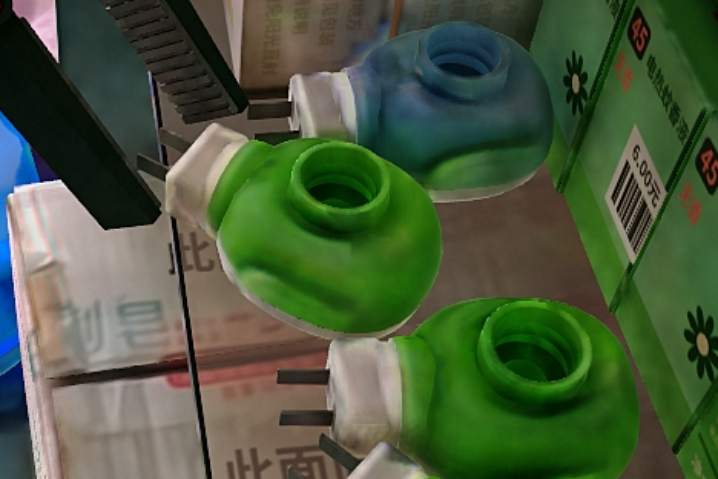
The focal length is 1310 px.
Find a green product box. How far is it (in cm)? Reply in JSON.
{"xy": [686, 310], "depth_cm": 33.5}
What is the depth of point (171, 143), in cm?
39.5
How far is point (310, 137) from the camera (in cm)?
38.5
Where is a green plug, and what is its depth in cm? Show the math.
Pixel: (310, 224)
Opposite edges: (242, 294), (331, 138)
Span in pixels = sqrt((331 - 242)^2 + (294 - 138)^2) = 180 px
True span ≈ 5.0 cm
Depth = focal length * true span / span in pixels = 1310 * 5.0 / 180 = 36.4 cm
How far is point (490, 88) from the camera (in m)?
0.380
